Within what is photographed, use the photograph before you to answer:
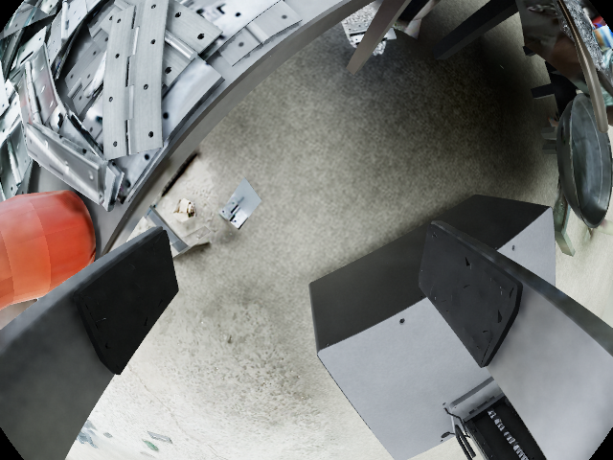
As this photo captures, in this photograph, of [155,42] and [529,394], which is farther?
[155,42]

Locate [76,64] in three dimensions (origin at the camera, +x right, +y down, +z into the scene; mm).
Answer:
(-236, -169, 137)

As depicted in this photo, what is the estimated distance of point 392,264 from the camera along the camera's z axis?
1.638 ft

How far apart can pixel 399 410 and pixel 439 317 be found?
24.2 centimetres

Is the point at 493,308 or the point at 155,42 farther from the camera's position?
the point at 155,42

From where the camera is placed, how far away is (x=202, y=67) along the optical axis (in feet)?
0.460

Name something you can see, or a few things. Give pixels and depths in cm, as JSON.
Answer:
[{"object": "grey metal hinge", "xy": [146, 57], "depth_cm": 12.3}, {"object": "dark round pan", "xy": [587, 190], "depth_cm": 34.3}, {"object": "steel hinge", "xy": [42, 147], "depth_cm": 12.2}]

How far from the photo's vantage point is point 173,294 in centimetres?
7.8

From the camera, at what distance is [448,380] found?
1.312 ft

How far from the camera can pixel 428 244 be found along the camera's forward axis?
7.7cm

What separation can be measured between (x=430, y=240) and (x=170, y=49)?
204 mm

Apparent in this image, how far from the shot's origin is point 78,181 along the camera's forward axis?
0.450 feet

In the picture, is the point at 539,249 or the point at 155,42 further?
the point at 539,249

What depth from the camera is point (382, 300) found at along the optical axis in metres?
0.404

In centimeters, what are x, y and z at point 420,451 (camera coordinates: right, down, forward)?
(32.7, 63.9, 46.9)

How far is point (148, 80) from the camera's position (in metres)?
0.128

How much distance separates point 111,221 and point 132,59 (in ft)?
0.448

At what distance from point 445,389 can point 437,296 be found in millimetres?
533
